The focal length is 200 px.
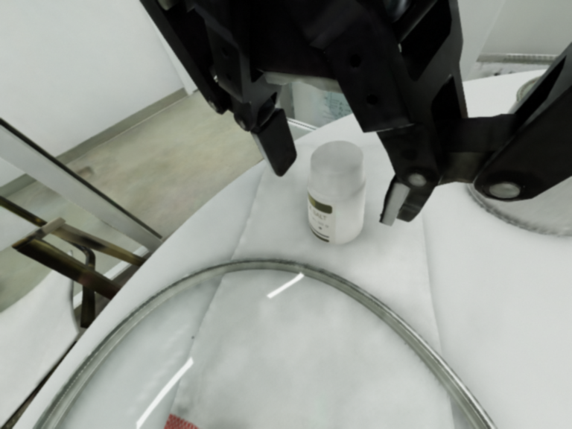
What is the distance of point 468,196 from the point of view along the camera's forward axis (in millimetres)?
166

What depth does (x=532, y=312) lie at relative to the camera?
4.55 inches

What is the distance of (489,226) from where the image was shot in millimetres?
148

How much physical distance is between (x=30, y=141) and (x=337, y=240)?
101.3 centimetres

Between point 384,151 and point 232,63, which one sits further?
point 384,151

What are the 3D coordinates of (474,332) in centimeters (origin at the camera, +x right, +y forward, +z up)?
(10.8, 11.5, -6.8)

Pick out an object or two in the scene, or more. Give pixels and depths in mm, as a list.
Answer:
- white salt shaker [328,211]: 125 mm

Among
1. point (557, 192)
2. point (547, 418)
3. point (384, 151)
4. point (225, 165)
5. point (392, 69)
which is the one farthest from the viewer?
point (225, 165)

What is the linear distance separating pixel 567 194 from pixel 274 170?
17.0 cm

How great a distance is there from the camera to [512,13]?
49.2 cm

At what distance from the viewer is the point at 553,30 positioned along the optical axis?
47.0 centimetres

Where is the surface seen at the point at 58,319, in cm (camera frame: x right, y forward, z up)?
(-53.8, 47.3, -24.9)

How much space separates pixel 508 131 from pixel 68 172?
43.25 inches

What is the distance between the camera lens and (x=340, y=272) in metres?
0.141

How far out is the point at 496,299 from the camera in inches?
4.81

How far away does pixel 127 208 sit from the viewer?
4.398 ft

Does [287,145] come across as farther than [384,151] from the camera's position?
No

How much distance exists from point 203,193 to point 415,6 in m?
1.384
